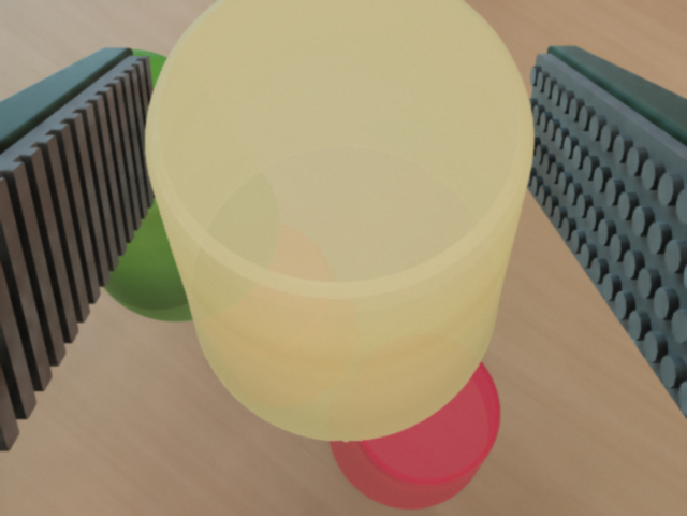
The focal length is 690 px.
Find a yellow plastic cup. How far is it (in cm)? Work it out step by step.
Pixel: (360, 314)
Endpoints: (162, 220), (518, 220)
Apparent size = 518 - 162 = 356 px
Real size ≈ 4.8 cm
Distance = focal length × real size / apparent size = 690 × 4.8 / 356 = 9.3 cm
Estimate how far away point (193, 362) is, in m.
0.34
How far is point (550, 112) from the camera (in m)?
0.10
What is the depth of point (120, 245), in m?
0.09
